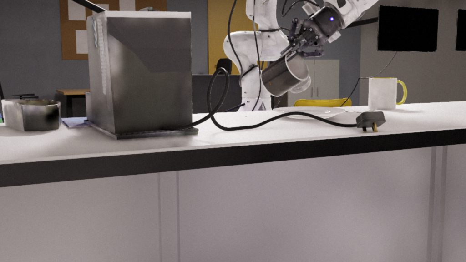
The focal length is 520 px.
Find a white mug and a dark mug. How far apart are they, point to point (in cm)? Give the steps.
White mug: at (378, 91), depth ≈ 154.7 cm
Dark mug: at (291, 70), depth ≈ 144.0 cm
Offset across the image ≈ 27.8 cm
Depth offset = 154.7 − 144.0 = 10.7 cm
Distance = √(offset across the image² + depth offset²) = √(27.8² + 10.7²) = 29.8 cm
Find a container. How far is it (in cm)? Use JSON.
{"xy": [37, 114], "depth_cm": 108.1}
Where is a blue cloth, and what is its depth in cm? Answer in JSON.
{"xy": [75, 123], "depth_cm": 118.5}
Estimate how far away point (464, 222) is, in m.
1.164
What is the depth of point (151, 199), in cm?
84.7
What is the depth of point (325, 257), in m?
1.010
